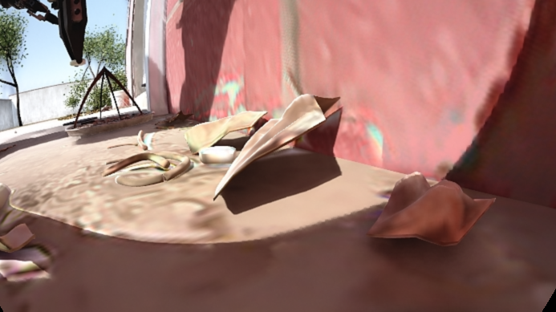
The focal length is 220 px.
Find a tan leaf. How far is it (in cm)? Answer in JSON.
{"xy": [242, 121], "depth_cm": 11.8}
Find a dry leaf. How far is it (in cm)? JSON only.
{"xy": [286, 131], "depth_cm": 5.9}
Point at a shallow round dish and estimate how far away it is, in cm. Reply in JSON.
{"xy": [99, 125], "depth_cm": 22.8}
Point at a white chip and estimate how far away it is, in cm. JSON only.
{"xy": [215, 152], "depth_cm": 10.4}
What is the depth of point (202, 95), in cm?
23.5
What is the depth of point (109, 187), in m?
0.08
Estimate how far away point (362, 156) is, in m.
0.09
